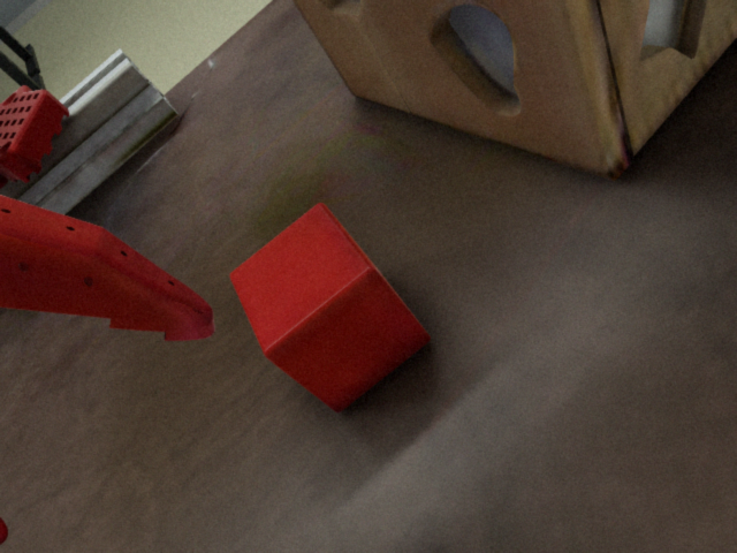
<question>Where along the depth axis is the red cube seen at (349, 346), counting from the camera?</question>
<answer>In camera coordinates, the red cube seen at (349, 346) has a depth of 156 mm.</answer>
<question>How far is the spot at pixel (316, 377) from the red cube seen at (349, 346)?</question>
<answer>The Euclidean distance from the spot at pixel (316, 377) to the red cube seen at (349, 346) measures 13 mm.</answer>
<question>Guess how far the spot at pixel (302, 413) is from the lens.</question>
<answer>Along the camera's viewing axis, the spot at pixel (302, 413) is 179 mm out.</answer>
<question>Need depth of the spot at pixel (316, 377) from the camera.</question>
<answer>The depth at the spot at pixel (316, 377) is 158 mm.</answer>
